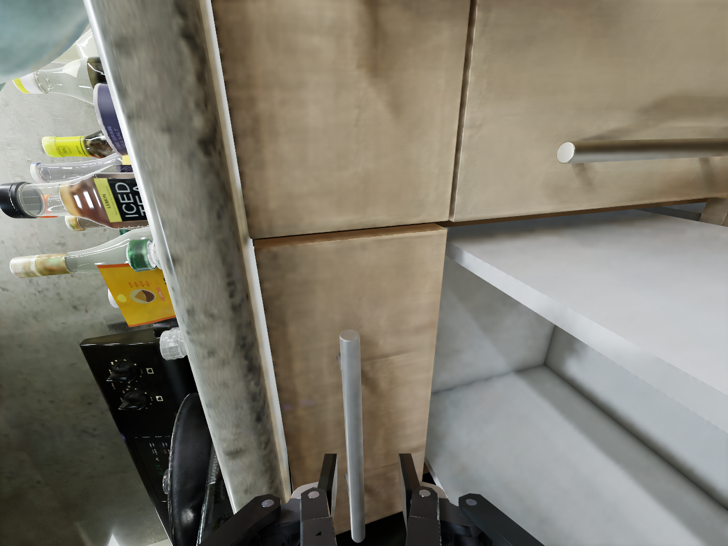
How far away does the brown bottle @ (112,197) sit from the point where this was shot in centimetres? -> 33.3 centimetres
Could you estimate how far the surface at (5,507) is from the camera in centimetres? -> 77.7 centimetres
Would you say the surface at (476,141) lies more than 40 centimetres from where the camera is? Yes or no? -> no
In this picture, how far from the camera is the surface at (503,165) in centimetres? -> 19.9 centimetres
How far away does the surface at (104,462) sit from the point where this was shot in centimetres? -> 81.4 centimetres
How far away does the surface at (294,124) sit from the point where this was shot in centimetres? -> 15.4 centimetres
